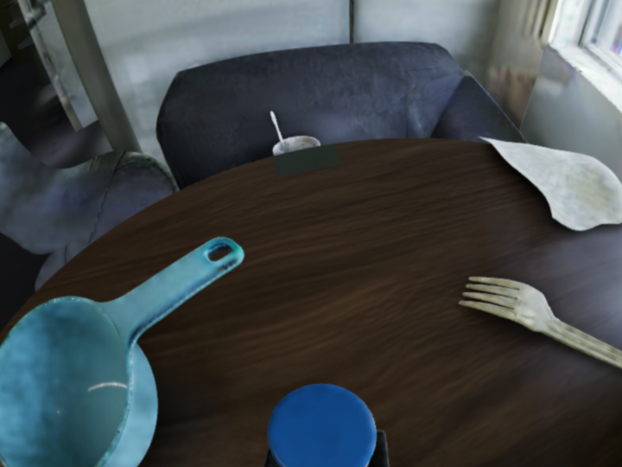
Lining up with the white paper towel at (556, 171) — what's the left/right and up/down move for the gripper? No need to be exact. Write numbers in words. Right by eighteen centimetres, up by nine centimetres
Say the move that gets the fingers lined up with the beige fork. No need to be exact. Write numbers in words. Right by eleven centimetres, up by two centimetres
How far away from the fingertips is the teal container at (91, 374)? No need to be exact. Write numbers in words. Fourteen centimetres
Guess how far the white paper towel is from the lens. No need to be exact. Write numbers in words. Twenty-seven centimetres
